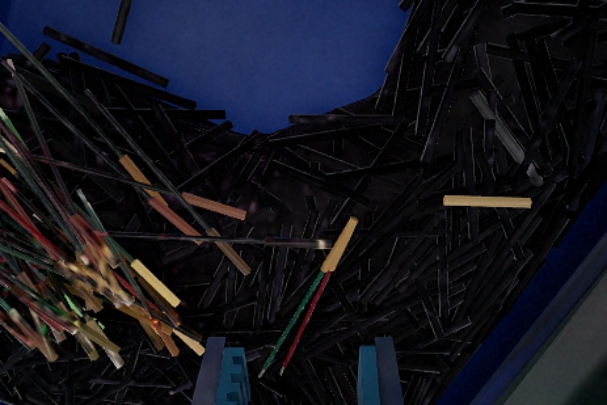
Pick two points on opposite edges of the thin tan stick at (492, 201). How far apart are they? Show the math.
Real size: about 2.0 cm
Edge pixels: (443, 200), (532, 202)
Size in pixels = sqrt((532 - 443)^2 + (202 - 200)^2) = 89 px
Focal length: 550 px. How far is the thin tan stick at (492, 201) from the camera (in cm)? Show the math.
Depth = focal length * real size / size in pixels = 550 * 2.0 / 89 = 12.4 cm
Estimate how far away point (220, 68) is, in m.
0.138
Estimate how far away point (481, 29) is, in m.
0.119
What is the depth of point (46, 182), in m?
0.116
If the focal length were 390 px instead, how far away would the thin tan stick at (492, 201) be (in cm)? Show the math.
Depth = focal length * real size / size in pixels = 390 * 2.0 / 89 = 8.8 cm
